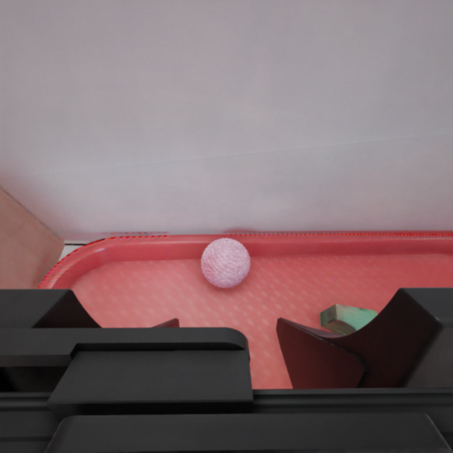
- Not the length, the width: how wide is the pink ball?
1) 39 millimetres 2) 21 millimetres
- 1)
